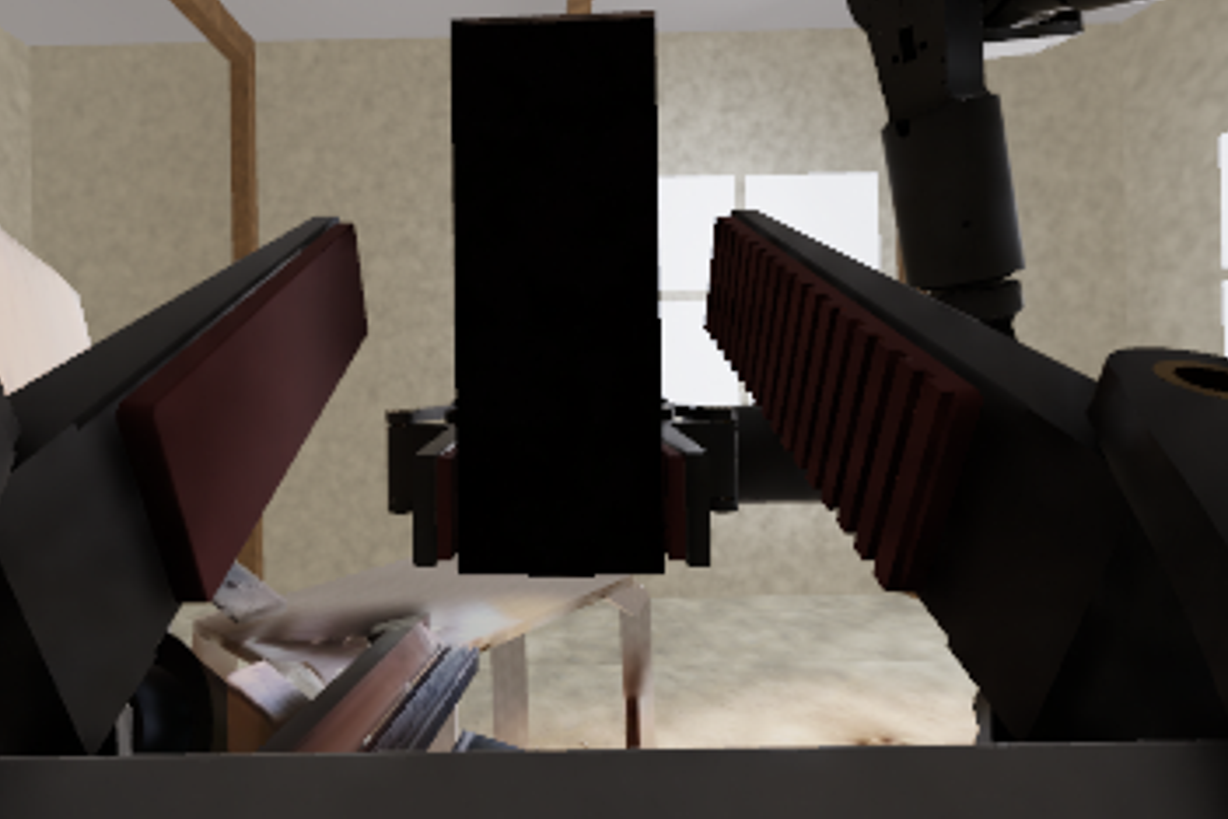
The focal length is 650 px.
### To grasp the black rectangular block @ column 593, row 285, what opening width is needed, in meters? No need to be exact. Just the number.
0.04

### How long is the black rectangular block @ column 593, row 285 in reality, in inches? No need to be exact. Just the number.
5

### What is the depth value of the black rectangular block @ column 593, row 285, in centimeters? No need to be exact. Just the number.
14

